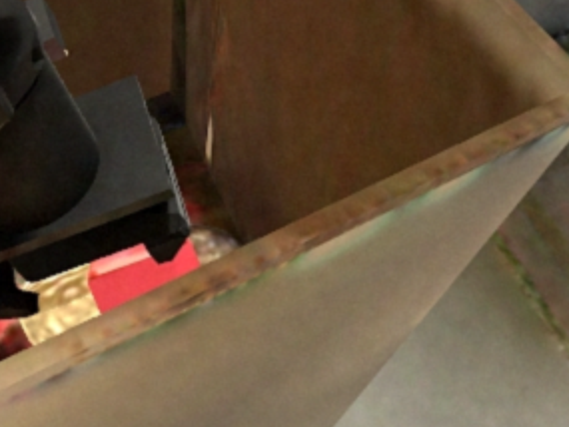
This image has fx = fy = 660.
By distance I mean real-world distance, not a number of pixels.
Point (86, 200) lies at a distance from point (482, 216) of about 0.13m.
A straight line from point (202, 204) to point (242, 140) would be 0.09m long.
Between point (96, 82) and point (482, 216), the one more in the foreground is point (482, 216).
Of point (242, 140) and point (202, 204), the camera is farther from point (202, 204).
